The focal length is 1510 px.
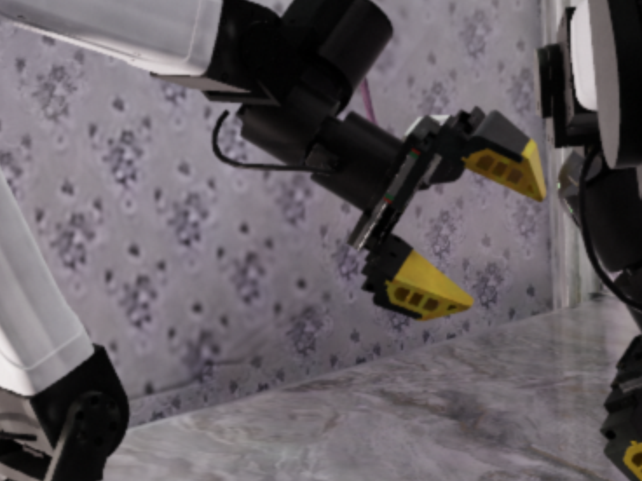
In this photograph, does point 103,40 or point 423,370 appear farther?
point 423,370

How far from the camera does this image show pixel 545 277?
1634 mm

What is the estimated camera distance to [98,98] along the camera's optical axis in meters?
1.306

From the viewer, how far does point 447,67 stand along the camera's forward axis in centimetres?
152.2

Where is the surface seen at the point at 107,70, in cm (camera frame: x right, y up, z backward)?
(-18.5, 14.7, -130.7)

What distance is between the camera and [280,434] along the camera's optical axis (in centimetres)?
125.4

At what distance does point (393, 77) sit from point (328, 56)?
1.413 feet

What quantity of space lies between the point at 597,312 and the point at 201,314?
1.384 ft

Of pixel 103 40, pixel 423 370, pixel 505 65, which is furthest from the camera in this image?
pixel 505 65

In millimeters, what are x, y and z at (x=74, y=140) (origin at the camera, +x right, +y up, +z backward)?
(-212, 86, -1297)

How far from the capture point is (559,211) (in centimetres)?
161.3

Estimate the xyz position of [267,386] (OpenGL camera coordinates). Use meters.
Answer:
(-0.051, -0.139, -1.444)

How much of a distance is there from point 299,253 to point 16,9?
23.38 inches

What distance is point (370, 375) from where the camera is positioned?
139.9 cm

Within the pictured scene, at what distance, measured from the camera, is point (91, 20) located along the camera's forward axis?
92.9 cm

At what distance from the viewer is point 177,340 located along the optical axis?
1.380 metres

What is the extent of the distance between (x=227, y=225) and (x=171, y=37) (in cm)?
44.8

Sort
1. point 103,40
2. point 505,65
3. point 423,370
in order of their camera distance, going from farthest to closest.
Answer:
1. point 505,65
2. point 423,370
3. point 103,40

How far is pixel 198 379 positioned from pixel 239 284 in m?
0.096

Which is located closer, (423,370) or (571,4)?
(423,370)

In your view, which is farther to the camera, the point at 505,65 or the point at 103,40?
the point at 505,65

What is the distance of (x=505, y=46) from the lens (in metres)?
1.561

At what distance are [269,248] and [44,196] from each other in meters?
0.238
